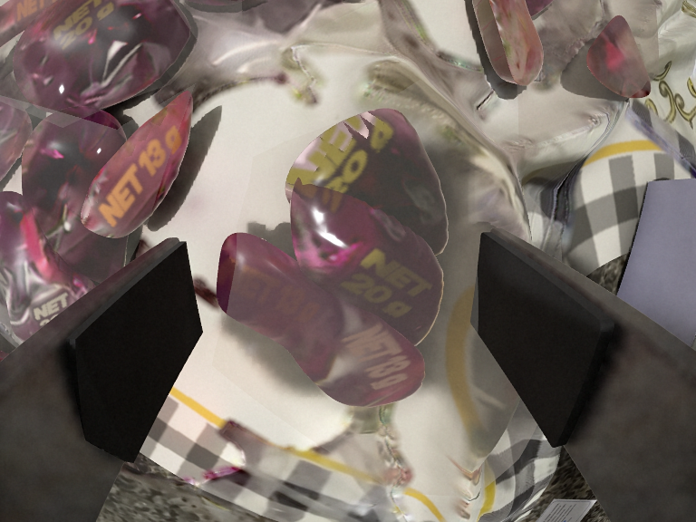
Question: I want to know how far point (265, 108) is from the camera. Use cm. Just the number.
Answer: 13.5

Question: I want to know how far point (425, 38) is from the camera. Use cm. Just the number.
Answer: 13.2

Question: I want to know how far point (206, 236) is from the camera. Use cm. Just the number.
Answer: 14.4

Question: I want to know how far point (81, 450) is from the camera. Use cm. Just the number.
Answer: 4.0

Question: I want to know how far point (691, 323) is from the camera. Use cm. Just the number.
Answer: 10.2

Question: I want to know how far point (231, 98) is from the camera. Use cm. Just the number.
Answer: 13.4

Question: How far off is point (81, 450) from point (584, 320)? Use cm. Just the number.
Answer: 8.4

